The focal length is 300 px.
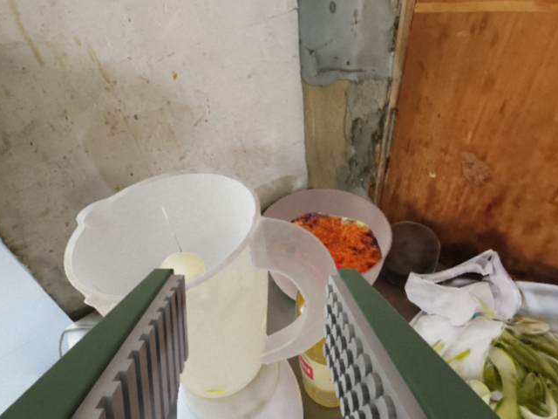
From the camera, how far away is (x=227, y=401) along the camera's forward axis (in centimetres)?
30.9

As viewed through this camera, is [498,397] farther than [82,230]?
Yes

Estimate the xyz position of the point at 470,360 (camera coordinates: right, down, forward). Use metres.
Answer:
(0.246, 0.195, 0.407)

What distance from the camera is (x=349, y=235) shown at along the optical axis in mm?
649

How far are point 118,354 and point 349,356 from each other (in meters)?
0.038

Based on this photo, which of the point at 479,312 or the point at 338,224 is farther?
the point at 338,224

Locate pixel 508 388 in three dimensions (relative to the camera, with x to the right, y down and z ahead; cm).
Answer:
(26.2, 20.6, 36.4)

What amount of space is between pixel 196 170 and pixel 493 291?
18.82 inches

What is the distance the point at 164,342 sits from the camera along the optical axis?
0.057 meters

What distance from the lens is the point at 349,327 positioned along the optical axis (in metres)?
0.054

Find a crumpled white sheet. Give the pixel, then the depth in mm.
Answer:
(454, 307), 444 mm

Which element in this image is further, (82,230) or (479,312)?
(479,312)

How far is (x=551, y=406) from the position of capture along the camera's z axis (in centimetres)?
33.9

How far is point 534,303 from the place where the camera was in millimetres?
478

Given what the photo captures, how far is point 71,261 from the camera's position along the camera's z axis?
201 mm

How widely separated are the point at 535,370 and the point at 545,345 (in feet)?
0.265

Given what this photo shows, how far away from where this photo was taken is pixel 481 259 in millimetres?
487

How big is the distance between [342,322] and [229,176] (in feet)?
0.720
